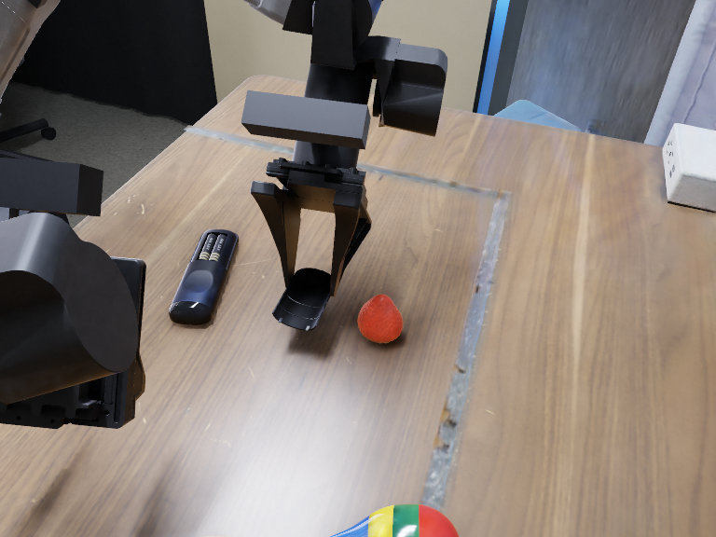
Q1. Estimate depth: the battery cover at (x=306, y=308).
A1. 54.5 centimeters

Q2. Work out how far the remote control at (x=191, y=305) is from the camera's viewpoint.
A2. 56.3 centimeters

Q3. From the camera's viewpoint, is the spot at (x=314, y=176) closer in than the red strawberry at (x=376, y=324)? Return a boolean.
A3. True

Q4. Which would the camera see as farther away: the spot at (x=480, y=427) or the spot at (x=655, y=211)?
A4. The spot at (x=655, y=211)

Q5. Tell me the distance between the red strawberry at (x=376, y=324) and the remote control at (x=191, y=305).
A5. 17.8 centimeters

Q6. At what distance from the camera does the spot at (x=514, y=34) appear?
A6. 197.6 centimeters

